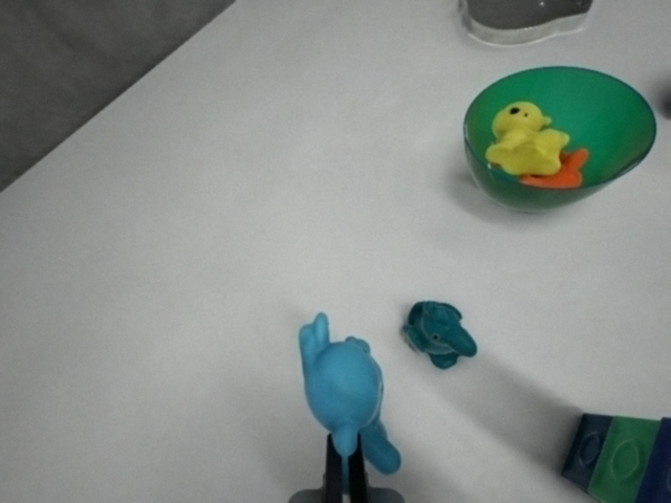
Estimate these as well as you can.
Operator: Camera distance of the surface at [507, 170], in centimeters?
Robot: ~30.7 centimeters
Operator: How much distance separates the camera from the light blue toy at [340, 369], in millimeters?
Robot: ~133 millimeters
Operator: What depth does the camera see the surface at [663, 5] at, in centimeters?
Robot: ~40.8 centimeters
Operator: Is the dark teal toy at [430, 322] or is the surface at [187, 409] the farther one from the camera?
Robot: the surface at [187, 409]
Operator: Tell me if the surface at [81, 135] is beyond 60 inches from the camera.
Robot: no
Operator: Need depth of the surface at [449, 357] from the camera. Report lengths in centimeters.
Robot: ~28.4 centimeters
